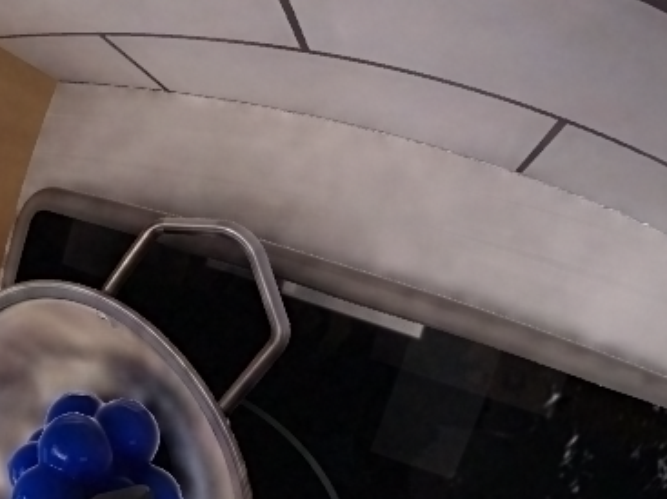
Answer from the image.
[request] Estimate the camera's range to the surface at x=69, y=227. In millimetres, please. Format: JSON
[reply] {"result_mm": 121}
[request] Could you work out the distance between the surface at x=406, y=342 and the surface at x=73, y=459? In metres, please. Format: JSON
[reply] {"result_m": 0.080}
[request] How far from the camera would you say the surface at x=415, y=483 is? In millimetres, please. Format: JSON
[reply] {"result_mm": 101}
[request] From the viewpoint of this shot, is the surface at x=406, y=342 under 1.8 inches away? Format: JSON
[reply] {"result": false}
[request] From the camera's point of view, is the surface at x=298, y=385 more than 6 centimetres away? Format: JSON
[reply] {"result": true}
